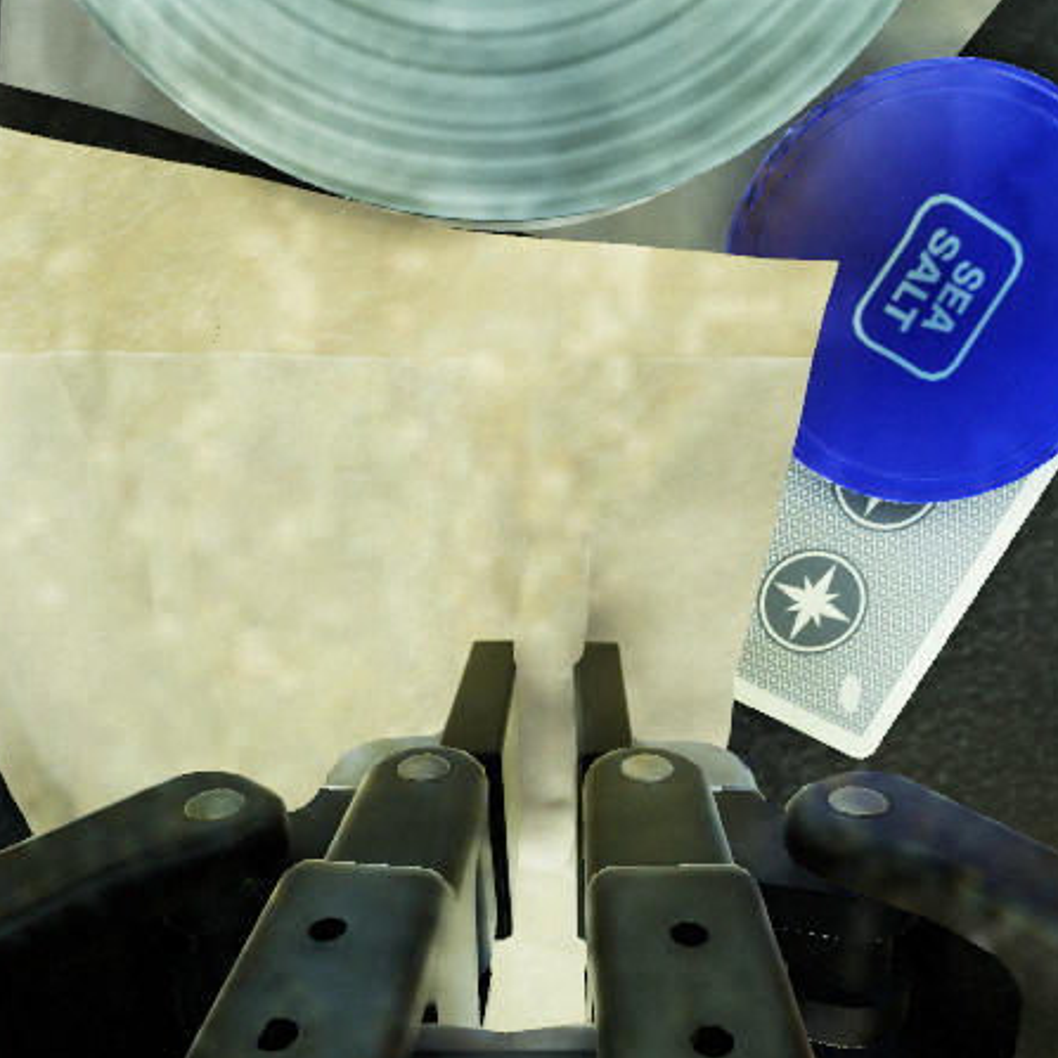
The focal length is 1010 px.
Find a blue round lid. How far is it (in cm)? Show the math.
Position in the image: (1026, 315)
Endpoints: (882, 68), (1016, 480)
Span in pixels = sqrt((1016 - 882)**2 + (480 - 68)**2) = 433 px
True span ~ 8.6 cm
Depth = focal length * true span / span in pixels = 1010 * 8.6 / 433 = 20.1 cm
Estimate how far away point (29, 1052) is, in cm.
7.6
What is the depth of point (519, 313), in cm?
14.6
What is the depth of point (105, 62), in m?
0.194
